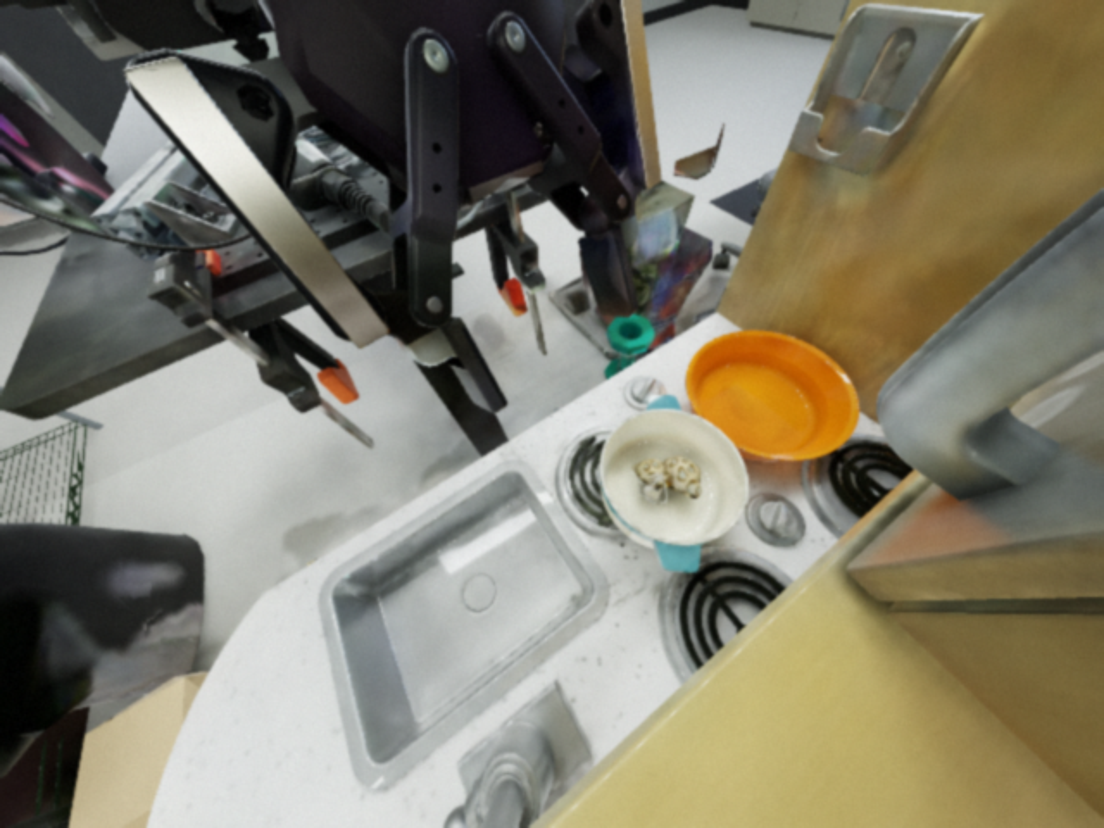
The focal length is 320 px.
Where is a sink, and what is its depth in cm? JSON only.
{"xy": [444, 604], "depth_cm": 37.5}
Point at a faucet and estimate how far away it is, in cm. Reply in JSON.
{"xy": [537, 728], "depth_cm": 24.3}
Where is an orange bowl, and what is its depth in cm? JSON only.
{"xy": [749, 387], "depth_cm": 38.1}
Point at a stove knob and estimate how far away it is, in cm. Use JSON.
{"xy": [785, 521], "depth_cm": 30.5}
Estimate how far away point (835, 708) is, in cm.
7.7
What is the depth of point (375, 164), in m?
0.093
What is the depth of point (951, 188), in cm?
23.8
